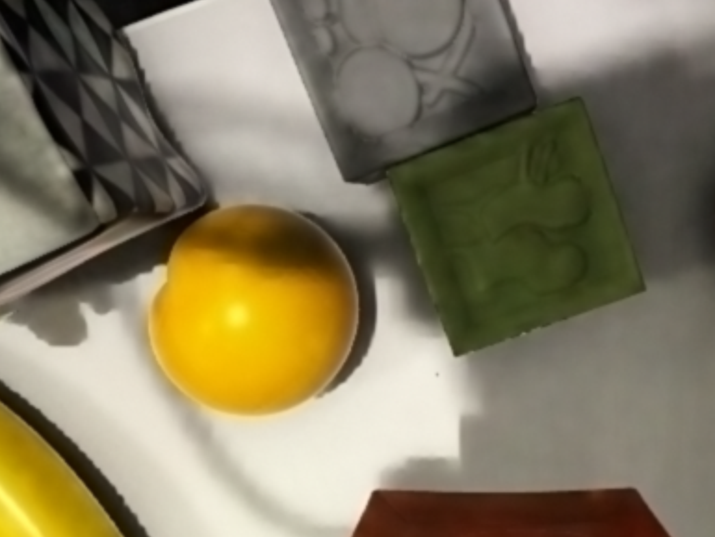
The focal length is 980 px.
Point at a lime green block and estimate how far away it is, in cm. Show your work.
Pixel: (480, 240)
Endpoints: (418, 261), (614, 192)
Apparent size = sqrt((614 - 418)^2 + (261 - 192)^2) = 208 px
Physical size ≈ 5.4 cm
Distance from the camera = focal length * physical size / apparent size = 980 * 5.4 / 208 = 25.4 cm
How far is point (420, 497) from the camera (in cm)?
20.3
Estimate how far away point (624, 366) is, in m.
0.317
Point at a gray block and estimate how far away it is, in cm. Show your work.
Pixel: (420, 38)
Endpoints: (304, 84), (501, 2)
Apparent size = sqrt((501 - 304)^2 + (84 - 2)^2) = 213 px
Physical size ≈ 5.3 cm
Distance from the camera = focal length * physical size / apparent size = 980 * 5.3 / 213 = 24.4 cm
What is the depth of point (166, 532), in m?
0.329
